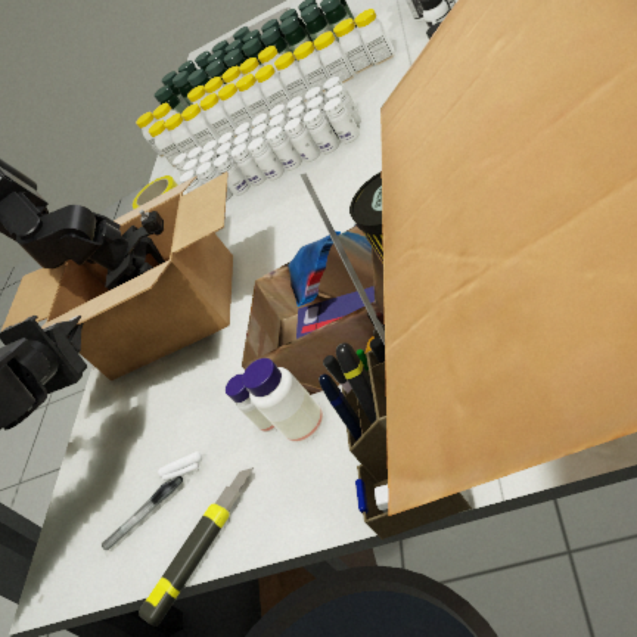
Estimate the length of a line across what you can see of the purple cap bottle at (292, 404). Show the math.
Actual span ~ 5.6 cm
Opposite edges: (272, 423), (306, 392)
Span in the image = sqrt((306 - 272)**2 + (423 - 392)**2) = 46 px
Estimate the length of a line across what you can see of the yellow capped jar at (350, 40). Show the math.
Actual span ~ 10.7 cm
Opposite edges: (341, 22), (365, 70)
Span in the image = sqrt((365 - 341)**2 + (70 - 22)**2) = 54 px
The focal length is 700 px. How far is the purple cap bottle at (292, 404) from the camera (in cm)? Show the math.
Depth = focal length * actual span / span in the image = 700 * 5.6 / 46 = 85.2 cm
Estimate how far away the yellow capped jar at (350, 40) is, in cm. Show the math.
Depth = focal length * actual span / span in the image = 700 * 10.7 / 54 = 138.7 cm
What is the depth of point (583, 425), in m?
0.301
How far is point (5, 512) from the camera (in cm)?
149.1
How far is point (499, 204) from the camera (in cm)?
42.3
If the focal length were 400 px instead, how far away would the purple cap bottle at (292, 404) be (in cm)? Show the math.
Depth = focal length * actual span / span in the image = 400 * 5.6 / 46 = 48.7 cm
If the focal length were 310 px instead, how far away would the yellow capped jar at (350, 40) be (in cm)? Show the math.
Depth = focal length * actual span / span in the image = 310 * 10.7 / 54 = 61.4 cm
